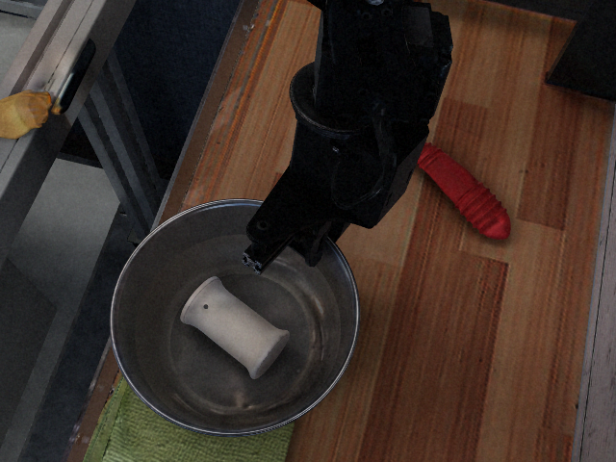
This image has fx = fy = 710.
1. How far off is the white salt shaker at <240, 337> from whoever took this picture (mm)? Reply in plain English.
Along the camera's viewing axis, the white salt shaker at <240, 337> is 357 mm out.
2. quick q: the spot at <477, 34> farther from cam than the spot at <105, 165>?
no
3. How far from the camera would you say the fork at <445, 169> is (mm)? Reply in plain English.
From the lens, the fork at <445, 169> is about 433 mm away.
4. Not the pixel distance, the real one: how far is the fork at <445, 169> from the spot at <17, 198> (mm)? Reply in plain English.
The direct distance between the fork at <445, 169> and the spot at <17, 198> works out to 275 mm.
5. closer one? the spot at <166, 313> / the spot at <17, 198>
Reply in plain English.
Of the spot at <166, 313> and the spot at <17, 198>, the camera is closer to the spot at <166, 313>.
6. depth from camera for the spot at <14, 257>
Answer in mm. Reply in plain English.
The photo places the spot at <14, 257> at a depth of 814 mm.
